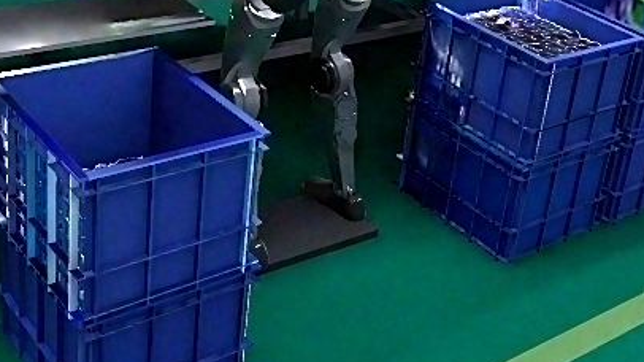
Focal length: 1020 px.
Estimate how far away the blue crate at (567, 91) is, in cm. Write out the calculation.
Physical span ≈ 51.8 cm
Edge pixels: (423, 29), (620, 118)
Span in the image = √((620 − 423)² + (118 − 29)²) = 216 px
Distance = focal length × physical span / span in the image = 1020 × 51.8 / 216 = 244.6 cm
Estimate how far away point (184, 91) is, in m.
1.858
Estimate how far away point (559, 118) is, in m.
2.297
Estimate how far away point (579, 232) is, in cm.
255.0
